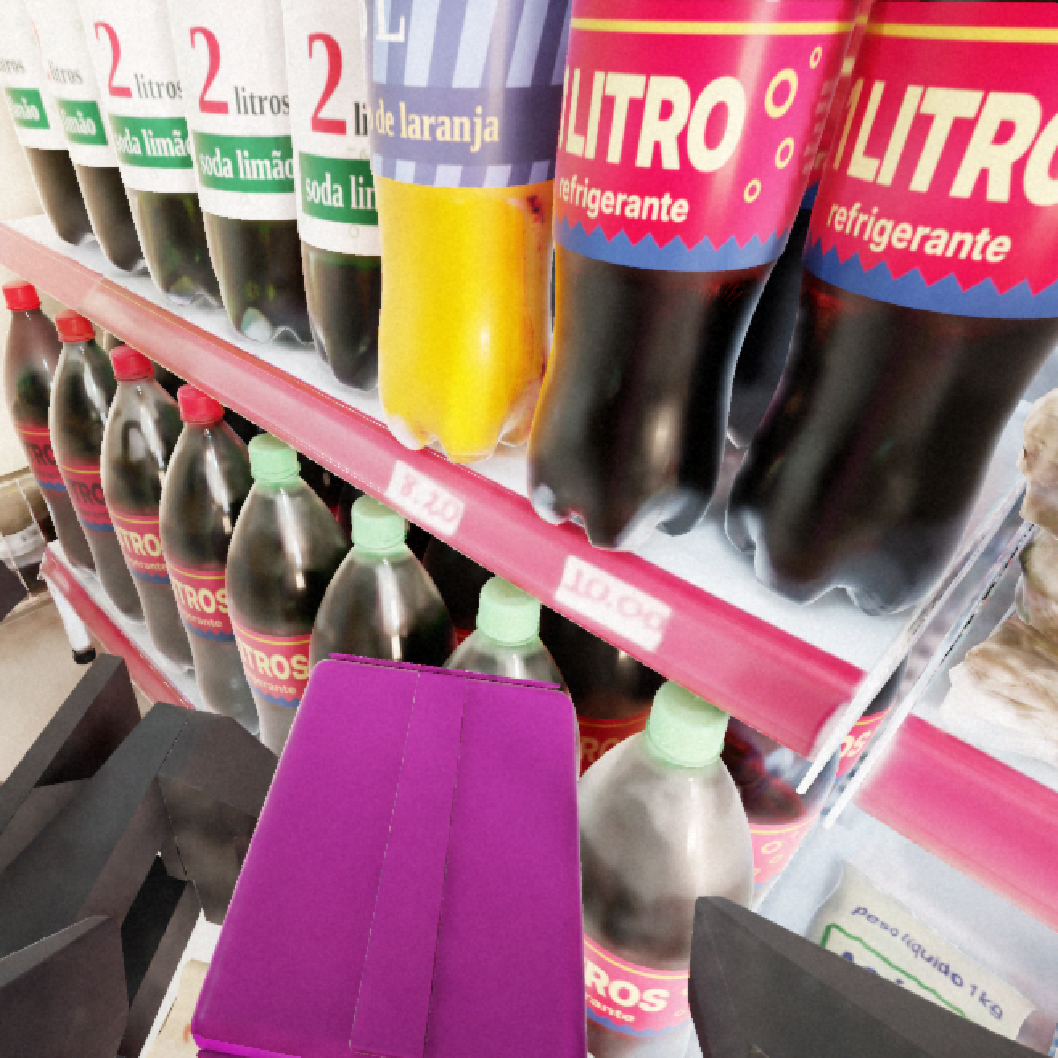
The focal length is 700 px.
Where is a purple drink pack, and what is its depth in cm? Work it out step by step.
Location: (399, 843)
Endpoints: (228, 908), (583, 956)
Span in pixels = sqrt((583 - 228)^2 + (956 - 908)^2) = 358 px
Real span ≈ 3.8 cm
Distance = focal length * real span / span in pixels = 700 * 3.8 / 358 = 7.4 cm
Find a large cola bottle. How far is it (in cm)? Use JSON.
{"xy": [637, 295], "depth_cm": 22.6}
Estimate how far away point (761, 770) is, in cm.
35.2
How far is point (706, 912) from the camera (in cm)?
7.4
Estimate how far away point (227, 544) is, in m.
0.524
